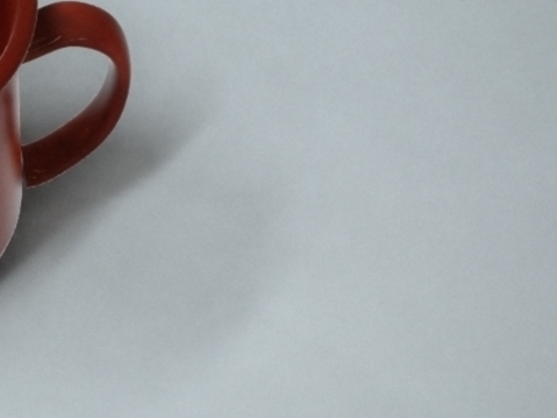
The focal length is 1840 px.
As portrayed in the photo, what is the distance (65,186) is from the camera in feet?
1.595

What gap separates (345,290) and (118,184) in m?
0.068

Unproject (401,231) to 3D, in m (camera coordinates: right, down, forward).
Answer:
(0.032, 0.006, 0.485)

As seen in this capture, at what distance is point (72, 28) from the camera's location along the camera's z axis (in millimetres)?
432

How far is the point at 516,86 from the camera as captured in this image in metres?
0.518

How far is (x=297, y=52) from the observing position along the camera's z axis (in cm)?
52.1

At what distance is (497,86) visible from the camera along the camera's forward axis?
0.518m

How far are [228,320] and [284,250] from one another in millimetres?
27

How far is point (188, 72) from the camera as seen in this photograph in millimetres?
513

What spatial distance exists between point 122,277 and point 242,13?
3.86 inches

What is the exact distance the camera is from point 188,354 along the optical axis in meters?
0.457

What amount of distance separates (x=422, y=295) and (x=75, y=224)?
0.092m

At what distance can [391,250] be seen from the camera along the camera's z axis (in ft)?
1.578

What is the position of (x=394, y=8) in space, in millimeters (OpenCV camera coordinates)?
(33, -57, 533)

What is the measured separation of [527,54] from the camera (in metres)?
0.526

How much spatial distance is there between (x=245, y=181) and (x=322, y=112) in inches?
1.28

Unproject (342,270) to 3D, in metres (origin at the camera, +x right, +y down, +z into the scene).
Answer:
(0.016, 0.016, 0.476)
